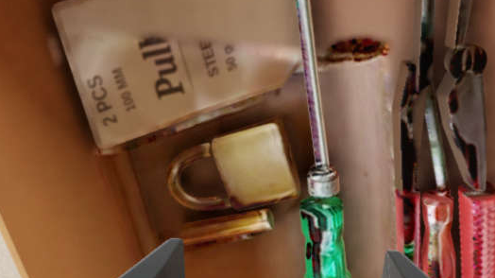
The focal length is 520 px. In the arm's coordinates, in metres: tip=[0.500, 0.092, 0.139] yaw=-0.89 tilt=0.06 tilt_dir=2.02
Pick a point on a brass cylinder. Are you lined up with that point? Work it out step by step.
Brass cylinder: pixel (255, 220)
Spot straight below the gripper: (306, 84)
Gap right in the picture ≈ -0.018 m
Gap up in the picture ≈ -0.064 m
Picture right, in the arm's axes = (cos(yaw), sin(yaw)) = (cos(-0.89), sin(-0.89)) = (0.629, -0.777)
Picture up, in the arm's axes = (-sin(yaw), cos(yaw)) = (0.777, 0.629)
Move = gap right · picture right + gap up · picture up = -0.018 · (0.629, -0.777) + (-0.064) · (0.777, 0.629) = (-0.061, -0.026) m
Goal = tip + move = (0.500, 0.092) + (-0.061, -0.026) = (0.439, 0.066) m
Distance to move = √((-0.061)² + (-0.026)²) = 0.066 m
Lined up (within 0.02 m)? 0.066 ≥ 0.02, so no
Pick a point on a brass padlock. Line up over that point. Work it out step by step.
Brass padlock: pixel (257, 153)
Spot straight below the gripper: (306, 84)
Gap right in the picture ≈ -0.018 m
Gap up in the picture ≈ -0.028 m
Picture right, in the arm's axes = (cos(yaw), sin(yaw)) = (cos(-0.89), sin(-0.89)) = (0.629, -0.777)
Picture up, in the arm's axes = (-sin(yaw), cos(yaw)) = (0.777, 0.629)
Move = gap right · picture right + gap up · picture up = -0.018 · (0.629, -0.777) + (-0.028) · (0.777, 0.629) = (-0.033, -0.004) m
Goal = tip + move = (0.500, 0.092) + (-0.033, -0.004) = (0.467, 0.088) m
Distance to move = √((-0.033)² + (-0.004)²) = 0.033 m
Lined up to begin with (within 0.02 m)? 0.033 ≥ 0.02, so no
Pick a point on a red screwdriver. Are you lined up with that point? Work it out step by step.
Red screwdriver: pixel (435, 226)
Spot straight below the gripper: (306, 84)
Gap right in the picture ≈ 0.059 m
Gap up in the picture ≈ -0.056 m
Picture right, in the arm's axes = (cos(yaw), sin(yaw)) = (cos(-0.89), sin(-0.89)) = (0.629, -0.777)
Picture up, in the arm's axes = (-sin(yaw), cos(yaw)) = (0.777, 0.629)
Move = gap right · picture right + gap up · picture up = 0.059 · (0.629, -0.777) + (-0.056) · (0.777, 0.629) = (-0.006, -0.081) m
Goal = tip + move = (0.500, 0.092) + (-0.006, -0.081) = (0.494, 0.011) m
Distance to move = √((-0.006)² + (-0.081)²) = 0.081 m
Lined up (within 0.02 m)? 0.081 ≥ 0.02, so no
